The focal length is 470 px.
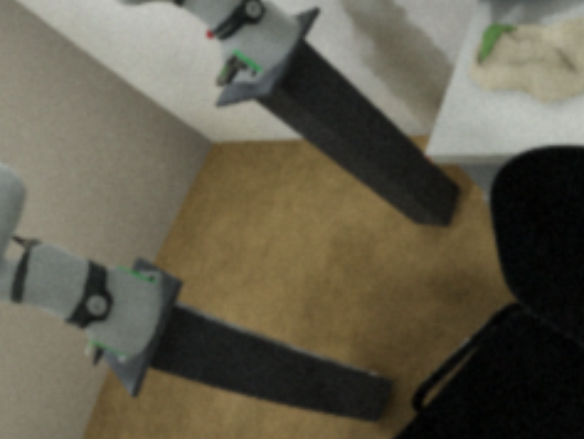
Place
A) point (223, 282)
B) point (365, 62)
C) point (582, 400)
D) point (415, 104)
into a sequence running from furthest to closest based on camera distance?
point (223, 282)
point (415, 104)
point (365, 62)
point (582, 400)

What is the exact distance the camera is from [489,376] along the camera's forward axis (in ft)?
2.06

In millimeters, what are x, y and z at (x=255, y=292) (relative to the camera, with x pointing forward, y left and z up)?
(1917, 155, -298)

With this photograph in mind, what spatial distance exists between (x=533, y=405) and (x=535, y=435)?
4.3 cm

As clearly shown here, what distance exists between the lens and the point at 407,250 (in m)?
1.43

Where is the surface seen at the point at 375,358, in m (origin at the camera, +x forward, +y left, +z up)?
(1.333, -0.237, -0.415)

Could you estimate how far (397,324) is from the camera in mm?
1330

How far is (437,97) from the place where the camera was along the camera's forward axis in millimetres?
1318

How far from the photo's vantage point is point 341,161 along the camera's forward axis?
1.20 meters

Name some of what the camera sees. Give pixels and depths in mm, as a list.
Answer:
- beige cloth [560, 62]: 427 mm

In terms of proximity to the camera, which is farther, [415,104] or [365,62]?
[415,104]

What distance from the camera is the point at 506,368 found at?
61.1cm

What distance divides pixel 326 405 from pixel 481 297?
49.3 centimetres

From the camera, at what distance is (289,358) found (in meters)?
1.02

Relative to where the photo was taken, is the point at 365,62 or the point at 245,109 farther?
the point at 245,109

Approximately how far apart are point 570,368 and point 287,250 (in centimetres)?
140.1

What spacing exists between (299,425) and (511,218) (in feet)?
3.90

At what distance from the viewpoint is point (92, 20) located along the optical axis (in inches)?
76.44
